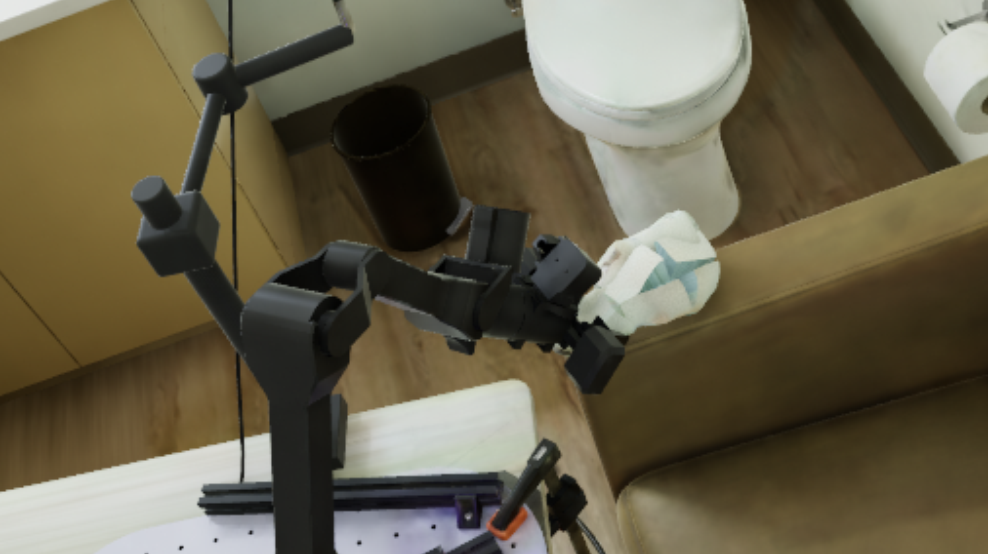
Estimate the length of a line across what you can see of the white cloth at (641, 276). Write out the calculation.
Physical size: about 10.3 cm
Edge pixels: (622, 240), (667, 323)
Size in pixels = sqrt((667 - 622)^2 + (323 - 240)^2) = 94 px
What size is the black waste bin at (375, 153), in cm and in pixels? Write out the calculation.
Physical size: about 33.3 cm
Edge pixels: (365, 91), (440, 241)
Size in pixels = sqrt((440 - 365)^2 + (241 - 91)^2) = 168 px
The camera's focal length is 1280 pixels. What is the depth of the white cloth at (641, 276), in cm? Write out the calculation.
Distance from the camera = focal length * physical size / size in pixels = 1280 * 10.3 / 94 = 140.3 cm
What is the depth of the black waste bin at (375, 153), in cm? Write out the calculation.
Distance from the camera = focal length * physical size / size in pixels = 1280 * 33.3 / 168 = 253.7 cm
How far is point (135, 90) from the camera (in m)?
2.08
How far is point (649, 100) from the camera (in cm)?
202.2
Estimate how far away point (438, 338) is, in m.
2.45
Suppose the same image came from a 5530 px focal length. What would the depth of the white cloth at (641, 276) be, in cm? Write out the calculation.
Distance from the camera = focal length * physical size / size in pixels = 5530 * 10.3 / 94 = 605.9 cm
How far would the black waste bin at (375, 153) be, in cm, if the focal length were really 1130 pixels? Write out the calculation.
Distance from the camera = focal length * physical size / size in pixels = 1130 * 33.3 / 168 = 224.0 cm
